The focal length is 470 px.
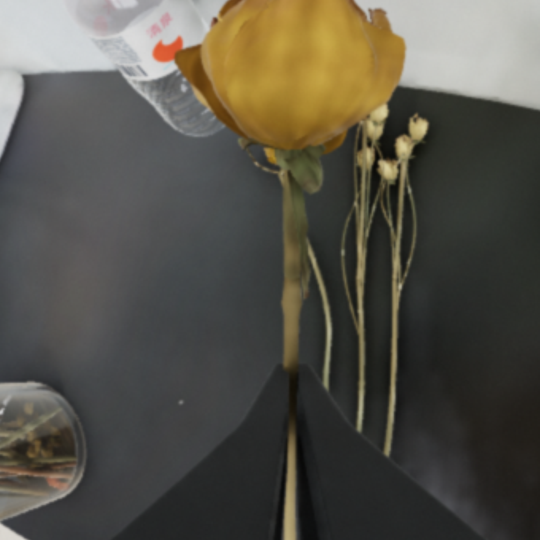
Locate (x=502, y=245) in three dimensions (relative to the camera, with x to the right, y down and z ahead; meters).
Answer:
(0.161, -0.016, 0.297)

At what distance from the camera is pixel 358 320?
313 millimetres

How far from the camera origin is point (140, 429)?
33.4 cm

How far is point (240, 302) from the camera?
1.091 ft

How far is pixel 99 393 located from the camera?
34.7 centimetres

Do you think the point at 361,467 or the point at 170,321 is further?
the point at 170,321

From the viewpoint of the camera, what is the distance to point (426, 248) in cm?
30.9

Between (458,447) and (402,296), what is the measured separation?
0.364 feet

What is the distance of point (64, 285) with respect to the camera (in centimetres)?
36.9

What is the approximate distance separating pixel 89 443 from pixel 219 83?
1.137 feet

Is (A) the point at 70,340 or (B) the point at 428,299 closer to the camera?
(B) the point at 428,299

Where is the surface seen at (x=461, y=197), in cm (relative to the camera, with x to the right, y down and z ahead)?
(13.5, -5.0, 30.9)

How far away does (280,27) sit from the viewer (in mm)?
63

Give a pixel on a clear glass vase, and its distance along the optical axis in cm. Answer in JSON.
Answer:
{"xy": [11, 431], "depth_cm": 26.6}

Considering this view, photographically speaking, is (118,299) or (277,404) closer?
(277,404)

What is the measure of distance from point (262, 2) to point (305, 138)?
0.081 ft

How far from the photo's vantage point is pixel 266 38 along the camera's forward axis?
64 millimetres

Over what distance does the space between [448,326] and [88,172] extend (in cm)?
31.6
